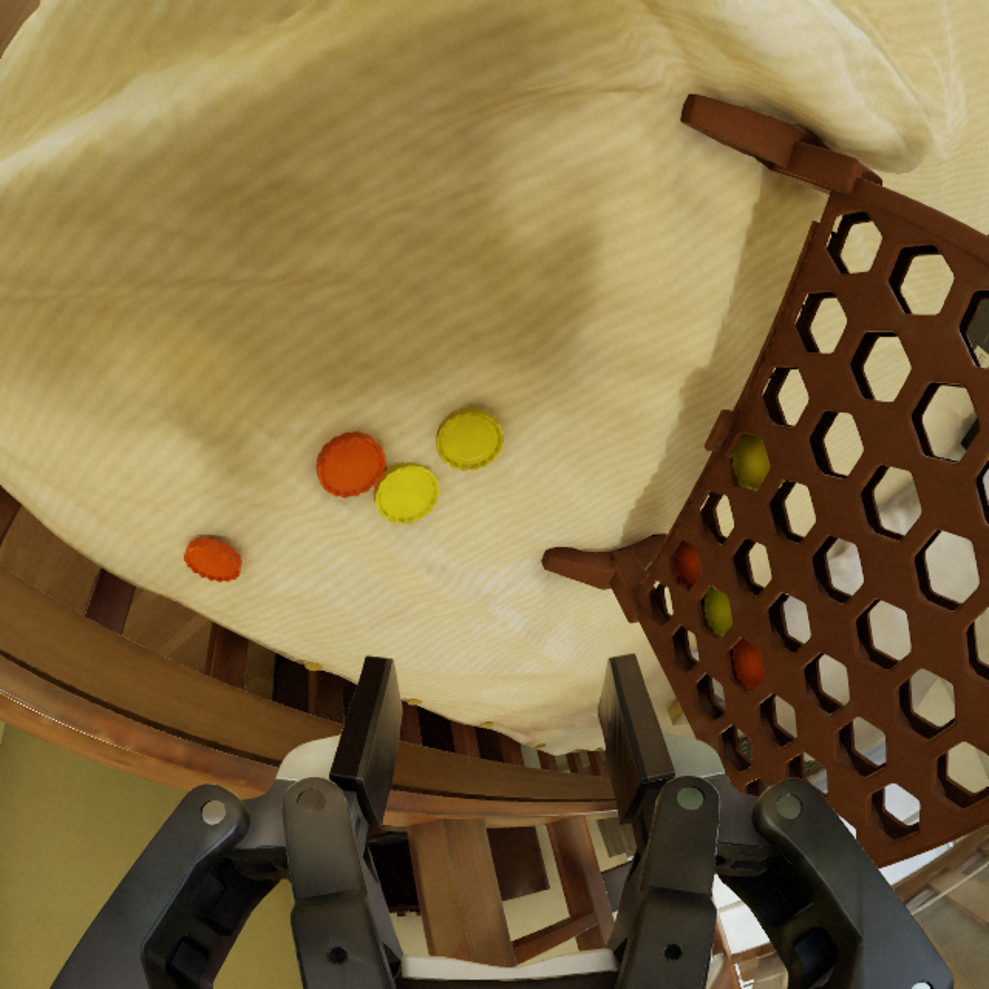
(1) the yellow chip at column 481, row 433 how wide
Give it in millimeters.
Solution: about 32mm
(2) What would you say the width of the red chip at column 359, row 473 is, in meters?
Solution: about 0.031m
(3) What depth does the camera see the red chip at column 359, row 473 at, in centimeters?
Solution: about 21.3cm
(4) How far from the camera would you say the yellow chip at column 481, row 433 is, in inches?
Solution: about 8.8in
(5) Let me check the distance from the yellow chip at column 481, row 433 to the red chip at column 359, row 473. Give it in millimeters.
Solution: about 59mm
